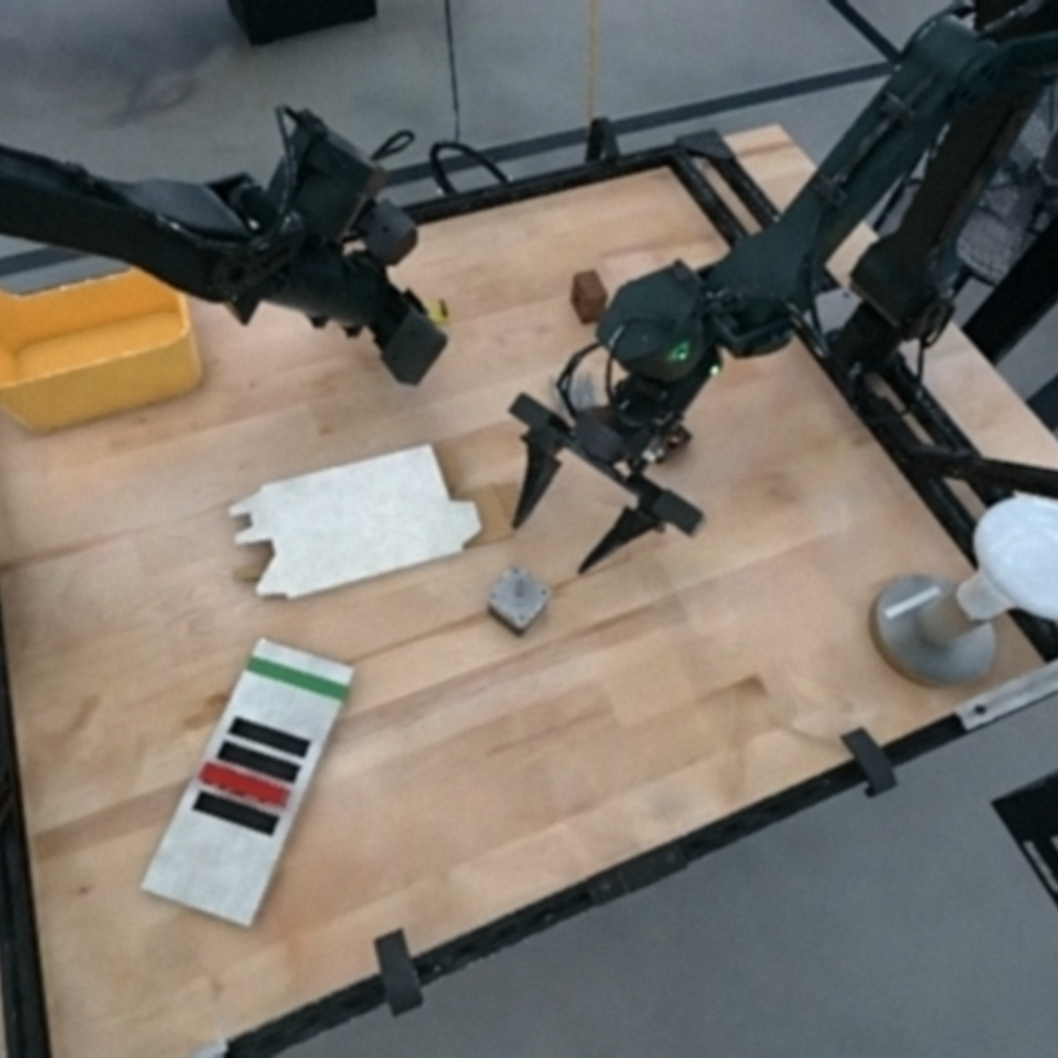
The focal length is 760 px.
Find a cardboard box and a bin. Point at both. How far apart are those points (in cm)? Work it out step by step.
Cardboard box: pixel (355, 534), depth ≈ 68.8 cm
Bin: pixel (84, 338), depth ≈ 80.3 cm
Offset across the image ≈ 37.1 cm
Depth offset = 80.3 − 68.8 = 11.5 cm
Total distance = √(offset across the image² + depth offset²) = √(37.1² + 11.5²) = 38.8 cm
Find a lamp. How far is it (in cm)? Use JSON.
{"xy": [1030, 565], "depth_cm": 52.6}
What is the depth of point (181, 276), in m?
0.492
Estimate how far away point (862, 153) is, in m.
0.495
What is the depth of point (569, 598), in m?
0.691
